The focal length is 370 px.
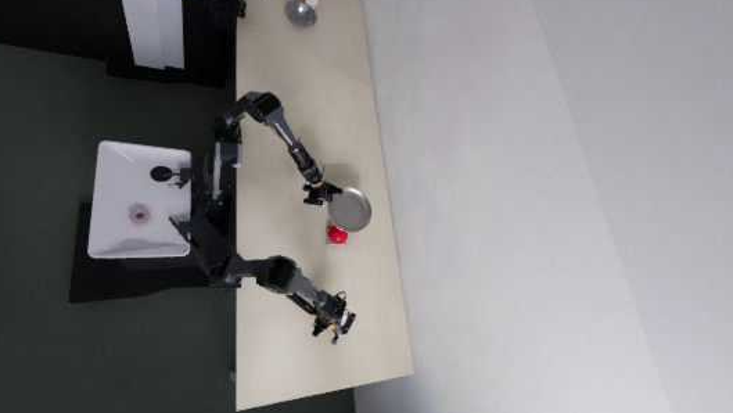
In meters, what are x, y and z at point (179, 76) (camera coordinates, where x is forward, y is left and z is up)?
(2.327, 1.147, 0.802)

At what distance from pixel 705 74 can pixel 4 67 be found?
294.7 centimetres

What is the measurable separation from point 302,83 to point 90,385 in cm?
169.8

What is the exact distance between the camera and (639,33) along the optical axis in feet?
2.50

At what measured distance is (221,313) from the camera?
2064 mm

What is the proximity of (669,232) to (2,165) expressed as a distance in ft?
8.79

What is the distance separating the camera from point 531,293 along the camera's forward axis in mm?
1024

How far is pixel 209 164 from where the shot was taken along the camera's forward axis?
151.8 cm

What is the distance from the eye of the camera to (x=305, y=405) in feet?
6.82

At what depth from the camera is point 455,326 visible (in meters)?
1.33

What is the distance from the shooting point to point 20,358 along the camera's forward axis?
1711mm

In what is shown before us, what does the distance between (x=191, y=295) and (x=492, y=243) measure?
162.4 centimetres

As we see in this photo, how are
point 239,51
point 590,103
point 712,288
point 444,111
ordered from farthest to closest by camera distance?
point 239,51
point 444,111
point 590,103
point 712,288

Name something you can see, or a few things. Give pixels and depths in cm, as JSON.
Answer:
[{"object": "grey metal bowl", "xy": [304, 18], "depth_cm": 198.5}, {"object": "silver metal plate", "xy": [347, 212], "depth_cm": 158.3}]

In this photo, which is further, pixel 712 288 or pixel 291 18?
pixel 291 18

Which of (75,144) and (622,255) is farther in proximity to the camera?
(75,144)

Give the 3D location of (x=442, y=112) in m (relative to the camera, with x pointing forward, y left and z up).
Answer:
(1.417, -0.296, 0.362)

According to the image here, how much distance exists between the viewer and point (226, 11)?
1.78 metres
